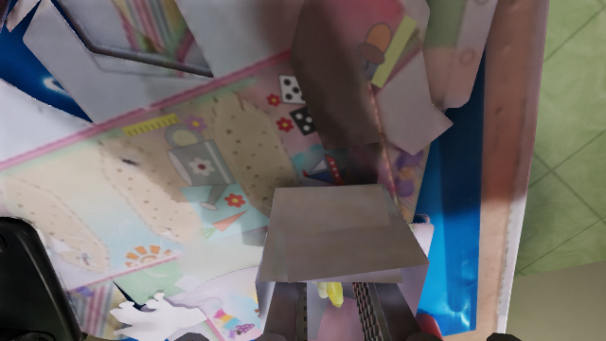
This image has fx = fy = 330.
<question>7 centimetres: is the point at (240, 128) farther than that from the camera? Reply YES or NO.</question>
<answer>YES</answer>
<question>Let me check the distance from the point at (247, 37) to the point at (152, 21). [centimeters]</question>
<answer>3.3</answer>
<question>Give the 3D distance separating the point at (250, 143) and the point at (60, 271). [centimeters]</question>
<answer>13.5</answer>
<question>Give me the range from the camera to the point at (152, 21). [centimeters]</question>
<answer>11.4</answer>
